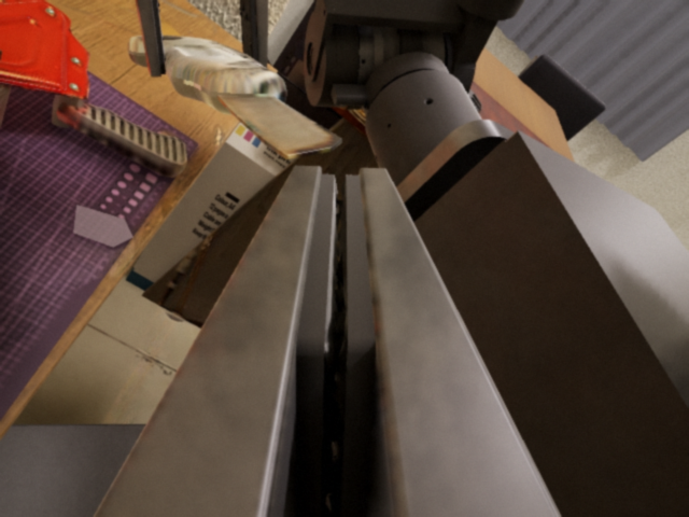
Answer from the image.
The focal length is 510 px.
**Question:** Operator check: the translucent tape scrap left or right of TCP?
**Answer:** left

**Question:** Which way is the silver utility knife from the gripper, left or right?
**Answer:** left

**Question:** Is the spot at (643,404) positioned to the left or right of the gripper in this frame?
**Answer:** right

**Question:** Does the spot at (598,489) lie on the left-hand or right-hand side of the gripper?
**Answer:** right

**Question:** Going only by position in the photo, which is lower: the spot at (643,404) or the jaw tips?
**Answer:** the spot at (643,404)

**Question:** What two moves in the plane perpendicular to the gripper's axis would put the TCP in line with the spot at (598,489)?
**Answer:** 3.9 inches right, 5.3 inches down

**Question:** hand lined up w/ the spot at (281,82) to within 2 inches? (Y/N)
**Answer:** Y

